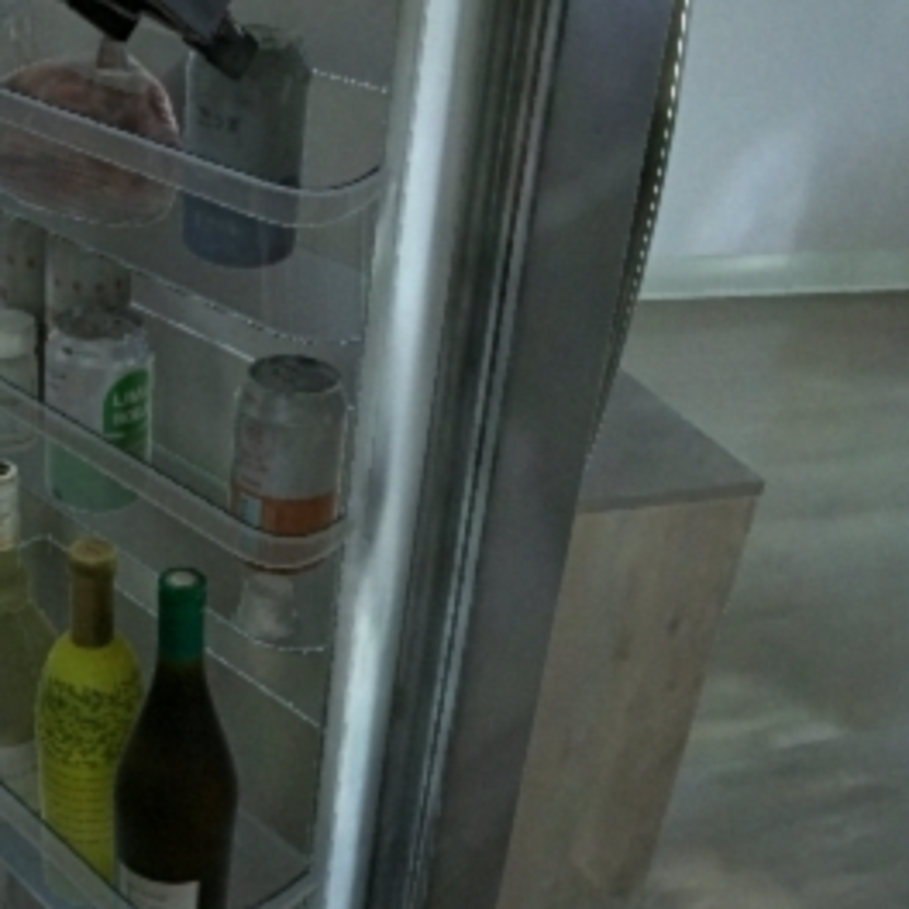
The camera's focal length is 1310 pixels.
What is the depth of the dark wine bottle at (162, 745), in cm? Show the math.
True size ≈ 6.2 cm
Edge pixels: (123, 745), (230, 745)
Size in the image = 230 - 123 = 107 px
Depth = focal length * true size / size in the image = 1310 * 6.2 / 107 = 75.9 cm
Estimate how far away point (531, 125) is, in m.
0.598
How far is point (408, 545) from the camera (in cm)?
71.5
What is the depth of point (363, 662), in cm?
72.6
